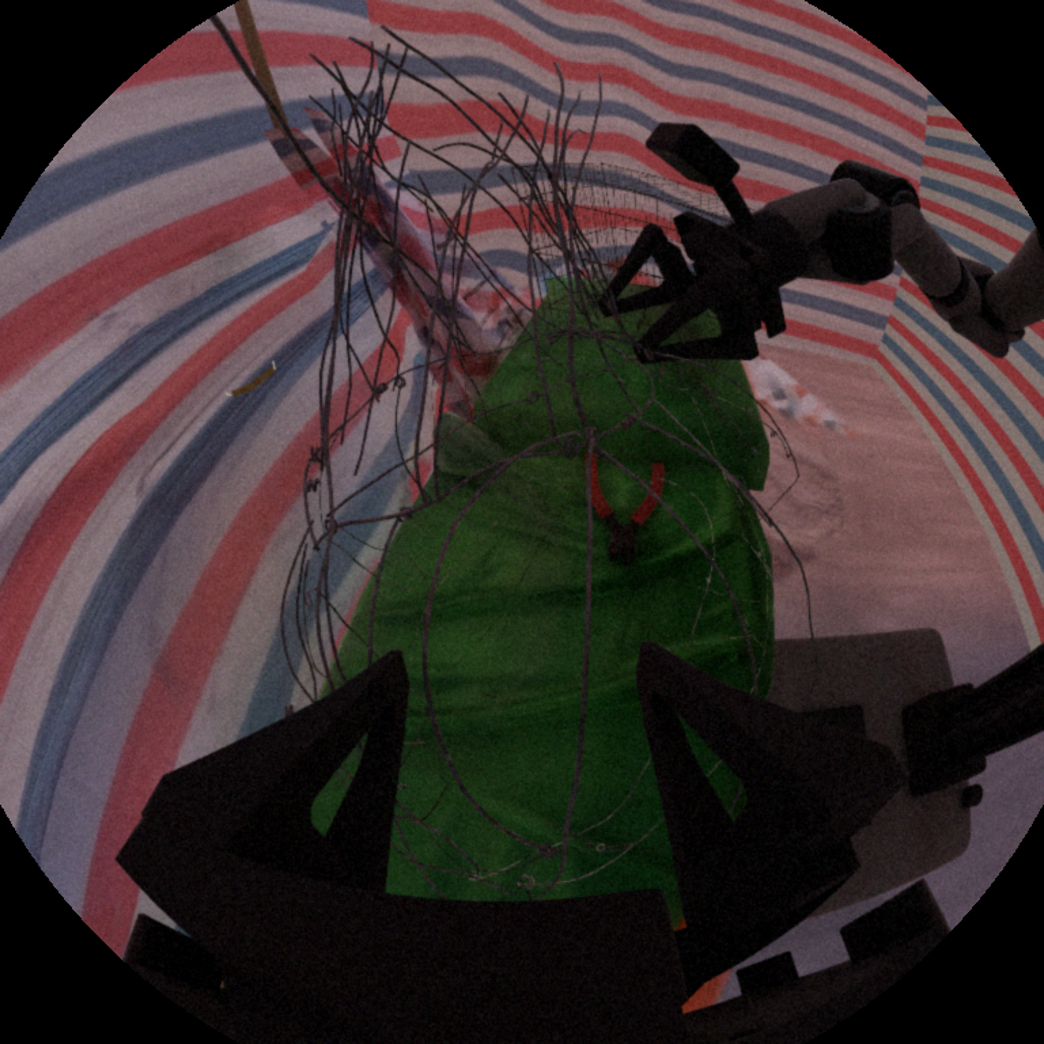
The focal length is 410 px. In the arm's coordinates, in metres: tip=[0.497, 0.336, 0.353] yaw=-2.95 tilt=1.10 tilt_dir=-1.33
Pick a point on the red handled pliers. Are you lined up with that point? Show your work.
Red handled pliers: at (624, 540)
Spot straight below the gripper: (552, 762)
Offset right in the picture: about 0.098 m
Offset up in the picture: about 0.230 m
Picture right, in the arm's axes = (cos(yaw), sin(yaw)) = (cos(-2.95), sin(-2.95)) = (-0.982, -0.190)
Picture up, in the arm's axes = (-sin(yaw), cos(yaw)) = (0.190, -0.982)
Move = offset right * picture right + offset up * picture up = 0.098 * (-0.982, -0.190) + 0.230 * (0.190, -0.982) = (-0.053, -0.244) m
Goal = tip + move = (0.497, 0.336) + (-0.053, -0.244) = (0.444, 0.092) m
Length of the move = sqrt((-0.053)^2 + (-0.244)^2) = 0.250 m
Lined up (within 0.02 m)? 0.250 >= 0.02, so no
